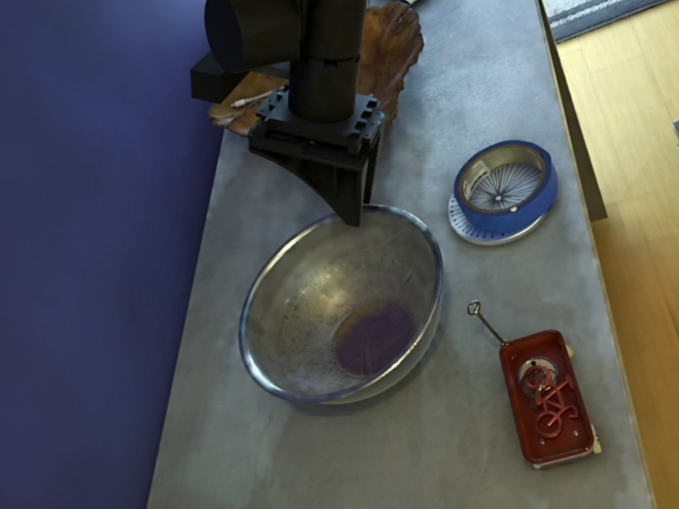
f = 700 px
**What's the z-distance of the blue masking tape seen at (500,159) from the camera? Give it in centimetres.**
Approximately 69.1 cm.

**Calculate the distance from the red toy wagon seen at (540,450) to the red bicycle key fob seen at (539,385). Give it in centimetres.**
Just about 4.8 cm.

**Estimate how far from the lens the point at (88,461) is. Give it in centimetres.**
Its depth is about 63.7 cm.

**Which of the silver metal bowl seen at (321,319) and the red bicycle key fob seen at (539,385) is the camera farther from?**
The silver metal bowl, by depth.

